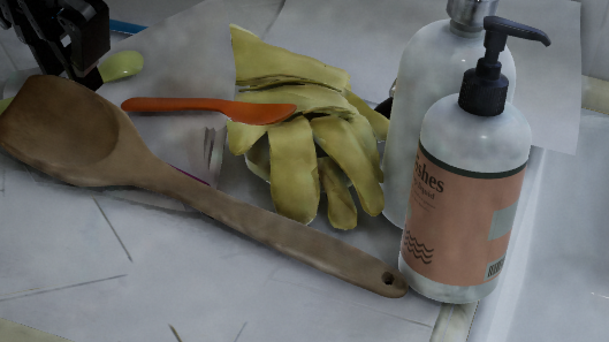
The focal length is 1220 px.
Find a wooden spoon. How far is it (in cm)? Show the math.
Pixel: (77, 129)
Endpoints: (11, 101), (372, 292)
Span in pixels = √((372 − 11)² + (292 − 101)²) = 408 px
Physical span ≈ 28.7 cm
Depth = focal length × physical span / span in pixels = 1220 × 28.7 / 408 = 85.8 cm
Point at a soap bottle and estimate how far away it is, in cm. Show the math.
Pixel: (453, 210)
Endpoints: (409, 190), (516, 209)
Span in pixels = √((516 − 409)² + (209 − 190)²) = 109 px
Physical span ≈ 6.6 cm
Depth = focal length × physical span / span in pixels = 1220 × 6.6 / 109 = 73.9 cm
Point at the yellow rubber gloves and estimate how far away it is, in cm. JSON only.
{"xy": [328, 138], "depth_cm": 81.8}
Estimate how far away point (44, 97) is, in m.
0.849
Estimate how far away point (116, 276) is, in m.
0.750
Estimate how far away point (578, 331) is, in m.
1.056
